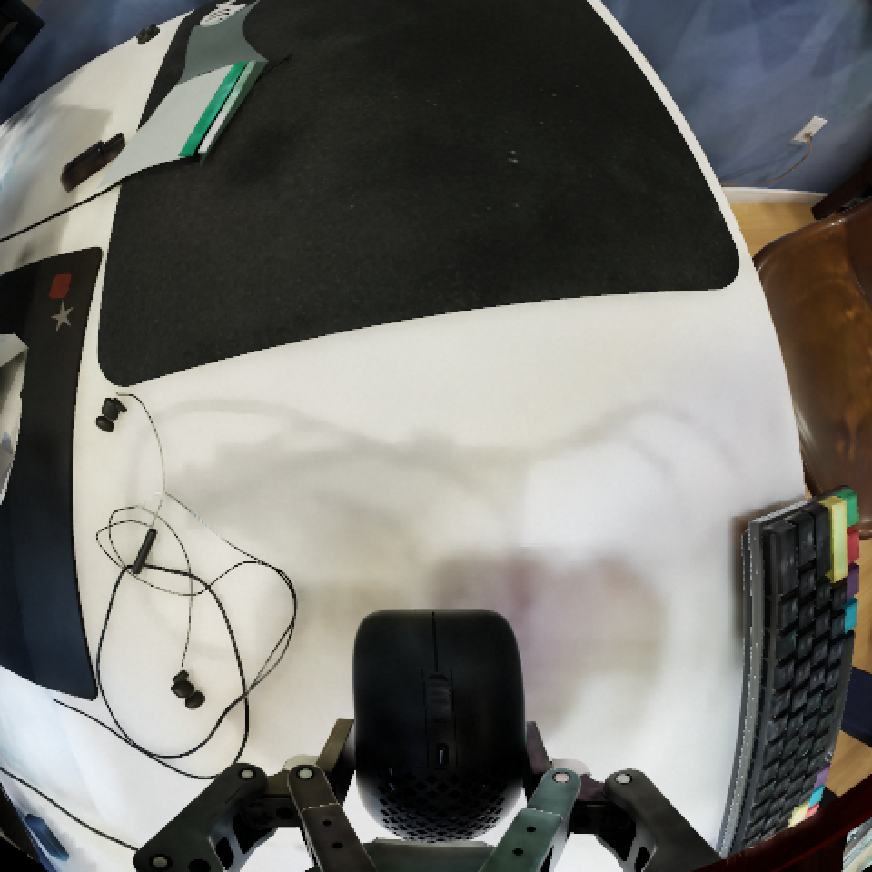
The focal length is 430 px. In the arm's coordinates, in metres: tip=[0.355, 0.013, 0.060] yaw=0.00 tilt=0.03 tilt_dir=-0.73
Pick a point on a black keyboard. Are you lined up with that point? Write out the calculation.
Black keyboard: pixel (818, 576)
Where the gripper would land: (437, 693)
Error right in the picture ≈ 0.210 m
Error up in the picture ≈ 0.047 m
Picture right, in the arm's axes = (cos(yaw), sin(yaw)) = (cos(0.00), sin(0.00)) = (1.000, 0.000)
Picture up, in the arm's axes = (-sin(yaw), cos(yaw)) = (0.000, 1.000)
Move = error right · picture right + error up · picture up = 0.210 · (1.000, 0.000) + 0.047 · (0.000, 1.000) = (0.210, 0.047) m
Goal = tip + move = (0.355, 0.013) + (0.210, 0.047) = (0.565, 0.060) m
Distance to move = √(0.210² + 0.047²) = 0.215 m
Lined up (within 0.02 m)? 0.215 ≥ 0.02, so no
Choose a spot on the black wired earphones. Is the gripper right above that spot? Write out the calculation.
Black wired earphones: pixel (144, 547)
Where the gripper would land: (437, 693)
Error right in the picture ≈ -0.157 m
Error up in the picture ≈ 0.068 m
Picture right, in the arm's axes = (cos(yaw), sin(yaw)) = (cos(0.00), sin(0.00)) = (1.000, 0.000)
Picture up, in the arm's axes = (-sin(yaw), cos(yaw)) = (0.000, 1.000)
Move = error right · picture right + error up · picture up = -0.157 · (1.000, 0.000) + 0.068 · (0.000, 1.000) = (-0.157, 0.068) m
Goal = tip + move = (0.355, 0.013) + (-0.157, 0.068) = (0.198, 0.081) m
Distance to move = √((-0.157)² + 0.068²) = 0.171 m
Lined up (within 0.02 m)? 0.171 ≥ 0.02, so no
